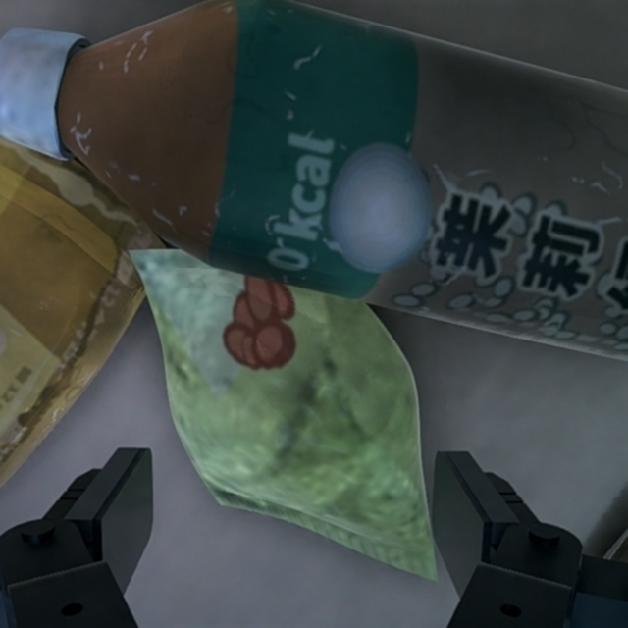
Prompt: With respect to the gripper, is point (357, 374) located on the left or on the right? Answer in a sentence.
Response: That's right.

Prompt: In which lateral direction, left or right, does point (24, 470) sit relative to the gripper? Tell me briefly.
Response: Should be left.

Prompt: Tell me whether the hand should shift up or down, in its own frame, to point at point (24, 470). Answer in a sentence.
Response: In the gripper's frame, pointing straight at point (24, 470) requires the gripper to move down.

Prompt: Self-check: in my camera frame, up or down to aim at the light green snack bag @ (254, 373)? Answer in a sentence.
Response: Head up to aim at the light green snack bag.

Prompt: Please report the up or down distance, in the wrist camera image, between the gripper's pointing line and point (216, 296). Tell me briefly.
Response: Roughly 1.6 inches up.

